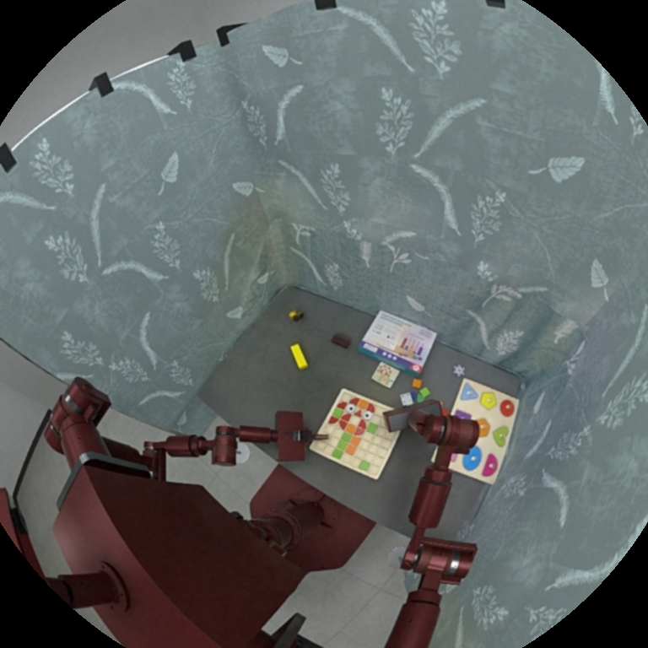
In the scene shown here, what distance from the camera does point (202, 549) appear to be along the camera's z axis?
236 millimetres

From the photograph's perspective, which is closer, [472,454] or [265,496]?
[472,454]

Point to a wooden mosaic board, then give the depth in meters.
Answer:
(374, 444), 0.699 meters

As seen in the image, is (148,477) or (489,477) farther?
(489,477)

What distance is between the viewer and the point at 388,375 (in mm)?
815

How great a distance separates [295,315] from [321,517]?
87.0 cm

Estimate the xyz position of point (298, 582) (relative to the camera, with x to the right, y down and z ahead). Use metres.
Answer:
(-0.042, 0.423, 0.277)

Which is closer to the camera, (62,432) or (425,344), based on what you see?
(62,432)

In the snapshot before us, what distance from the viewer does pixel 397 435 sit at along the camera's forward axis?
2.295 ft

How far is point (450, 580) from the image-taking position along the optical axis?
0.926ft

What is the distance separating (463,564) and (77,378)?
2.810 ft

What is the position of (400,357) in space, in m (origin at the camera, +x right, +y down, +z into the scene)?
(0.244, 0.106, 0.808)

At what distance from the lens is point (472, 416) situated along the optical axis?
2.234 ft

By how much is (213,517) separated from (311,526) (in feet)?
1.922

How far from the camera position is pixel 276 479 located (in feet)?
3.671

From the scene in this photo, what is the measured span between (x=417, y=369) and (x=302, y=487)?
2.664ft

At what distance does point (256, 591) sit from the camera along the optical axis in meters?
0.206

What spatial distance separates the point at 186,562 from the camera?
0.621ft

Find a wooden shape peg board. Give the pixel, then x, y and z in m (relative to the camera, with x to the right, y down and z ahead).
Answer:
(492, 417), at (0.524, 0.290, 0.663)
